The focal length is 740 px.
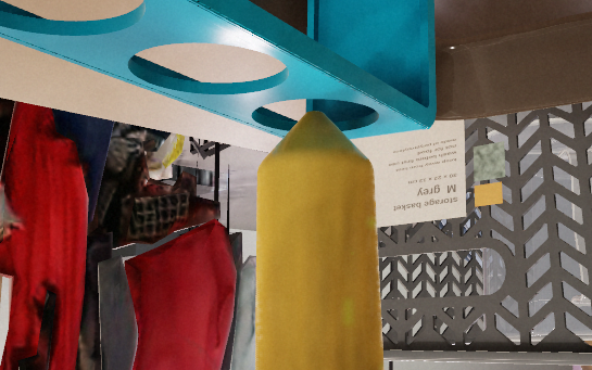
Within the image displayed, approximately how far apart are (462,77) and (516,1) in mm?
48

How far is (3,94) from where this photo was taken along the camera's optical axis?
0.36m

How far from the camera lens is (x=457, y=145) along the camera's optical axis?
0.36m

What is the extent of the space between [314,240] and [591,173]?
0.20 m

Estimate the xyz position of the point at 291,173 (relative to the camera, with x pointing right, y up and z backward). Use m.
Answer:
(-0.001, 0.003, -0.157)

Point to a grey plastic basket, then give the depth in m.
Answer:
[429, 188], 0.373 m

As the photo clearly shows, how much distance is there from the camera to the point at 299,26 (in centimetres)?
22.1

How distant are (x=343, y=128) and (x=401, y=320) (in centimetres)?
21.0

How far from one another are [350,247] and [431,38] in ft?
0.21

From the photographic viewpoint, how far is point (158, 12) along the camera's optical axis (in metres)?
0.11

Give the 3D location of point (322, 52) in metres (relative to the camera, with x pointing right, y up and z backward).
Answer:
(0.005, 0.025, -0.138)

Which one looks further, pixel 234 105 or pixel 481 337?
pixel 481 337

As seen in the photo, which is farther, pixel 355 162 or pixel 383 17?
pixel 383 17

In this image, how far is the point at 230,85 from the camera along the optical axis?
0.15m

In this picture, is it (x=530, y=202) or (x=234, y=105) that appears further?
(x=530, y=202)

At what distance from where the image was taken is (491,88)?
28.3cm

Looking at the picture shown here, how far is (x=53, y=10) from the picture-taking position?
0.26 m

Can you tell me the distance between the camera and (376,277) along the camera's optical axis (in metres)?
0.16
